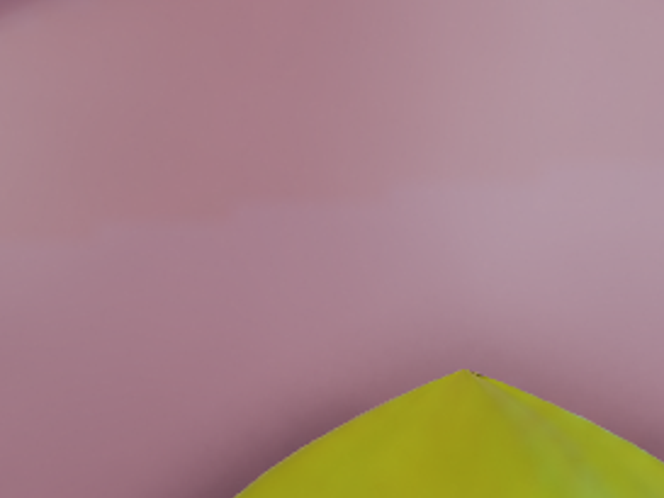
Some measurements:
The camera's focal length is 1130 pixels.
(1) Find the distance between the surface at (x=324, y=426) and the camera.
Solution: ~96 millimetres
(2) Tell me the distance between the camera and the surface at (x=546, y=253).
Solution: ~95 millimetres
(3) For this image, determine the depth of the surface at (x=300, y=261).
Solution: ~97 millimetres
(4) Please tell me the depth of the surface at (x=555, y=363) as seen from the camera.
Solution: ~95 millimetres
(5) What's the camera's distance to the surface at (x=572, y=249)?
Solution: ~95 millimetres
